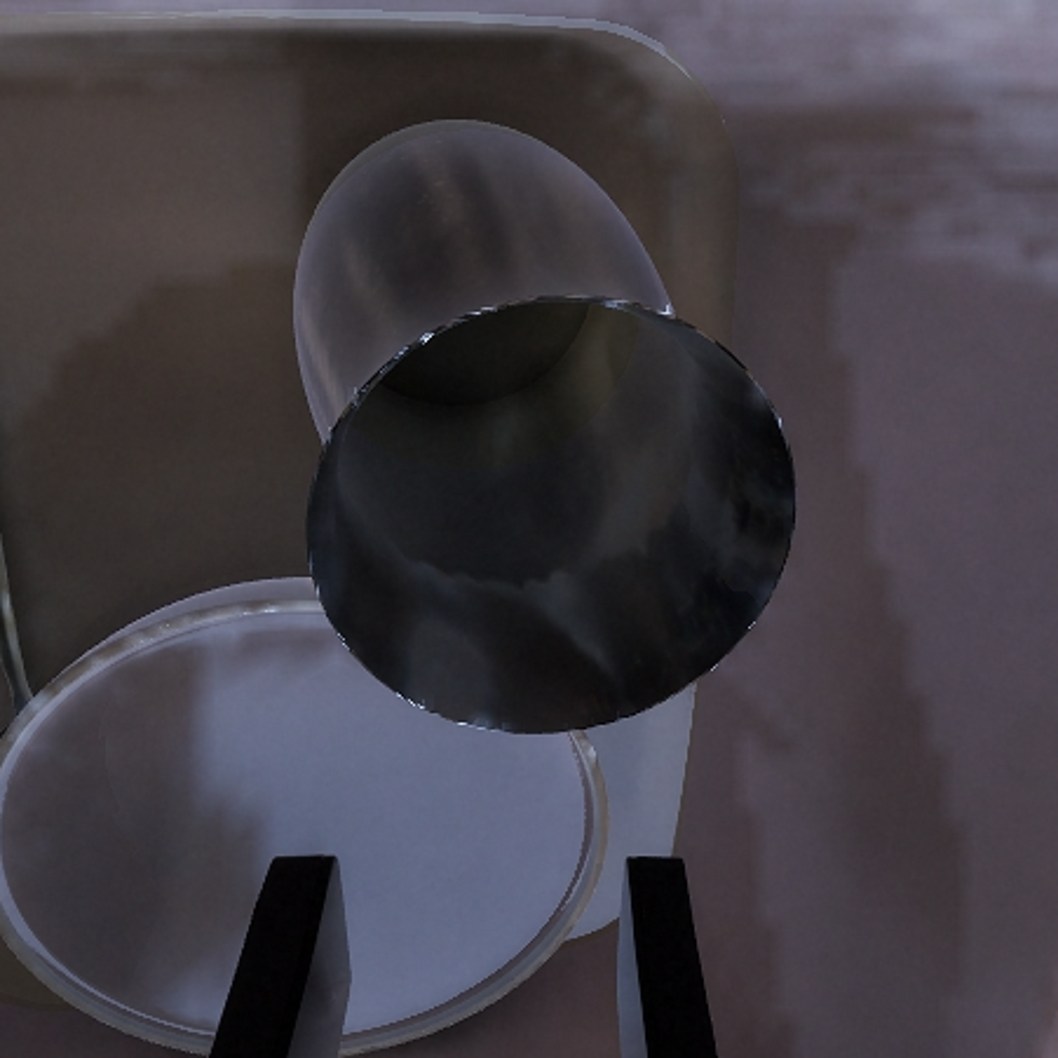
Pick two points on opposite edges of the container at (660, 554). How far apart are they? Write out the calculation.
True size: about 7.0 cm
Edge pixels: (316, 595), (673, 308)
Apparent size = sqrt((673 - 316)^2 + (595 - 308)^2) = 458 px
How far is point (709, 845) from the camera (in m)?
0.35
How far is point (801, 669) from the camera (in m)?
0.28
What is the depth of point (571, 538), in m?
0.24
